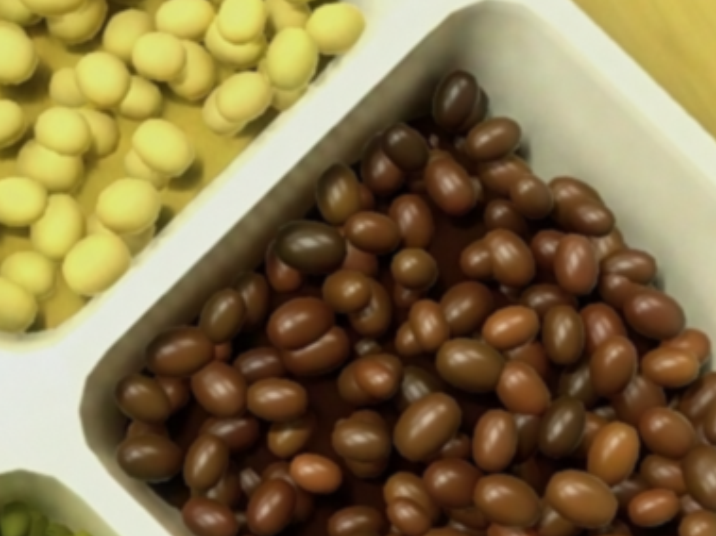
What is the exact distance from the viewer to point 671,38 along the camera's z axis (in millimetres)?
321

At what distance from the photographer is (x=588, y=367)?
301mm

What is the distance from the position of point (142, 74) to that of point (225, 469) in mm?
50

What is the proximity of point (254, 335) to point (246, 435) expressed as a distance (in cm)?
1.3

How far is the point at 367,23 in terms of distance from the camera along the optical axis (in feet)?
1.013

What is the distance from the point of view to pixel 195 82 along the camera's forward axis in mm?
304

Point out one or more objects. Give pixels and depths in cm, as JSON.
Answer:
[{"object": "red beans", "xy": [441, 440], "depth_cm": 29.2}]

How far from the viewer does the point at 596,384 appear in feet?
0.982

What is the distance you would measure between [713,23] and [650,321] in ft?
0.150

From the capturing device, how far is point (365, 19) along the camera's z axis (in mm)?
309

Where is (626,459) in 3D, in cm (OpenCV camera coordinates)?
(3.2, 2.3, 29.6)

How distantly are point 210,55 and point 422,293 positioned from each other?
0.041 metres

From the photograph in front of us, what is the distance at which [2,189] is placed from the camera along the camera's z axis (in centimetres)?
29.9

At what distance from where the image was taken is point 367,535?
0.293 metres

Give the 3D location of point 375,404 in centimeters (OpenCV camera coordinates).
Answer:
(0.2, 1.7, 30.0)
